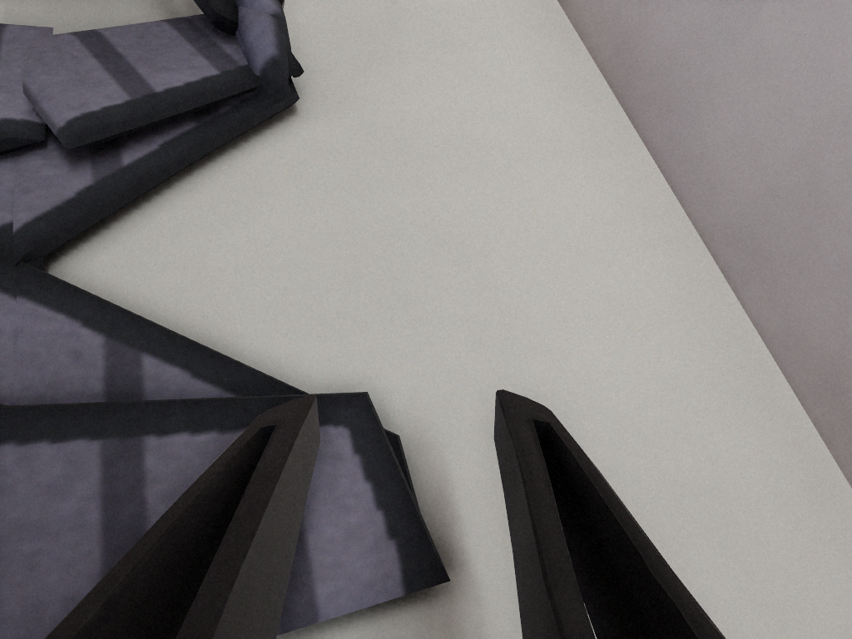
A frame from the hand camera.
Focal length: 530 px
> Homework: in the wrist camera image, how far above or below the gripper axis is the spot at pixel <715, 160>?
up 27 mm
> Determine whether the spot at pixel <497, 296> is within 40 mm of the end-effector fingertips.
no
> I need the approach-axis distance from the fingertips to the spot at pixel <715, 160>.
121 mm
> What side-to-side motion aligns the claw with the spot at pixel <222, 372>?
left 40 mm
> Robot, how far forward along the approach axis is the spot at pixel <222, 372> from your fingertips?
26 mm
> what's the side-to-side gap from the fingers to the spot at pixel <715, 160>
right 105 mm
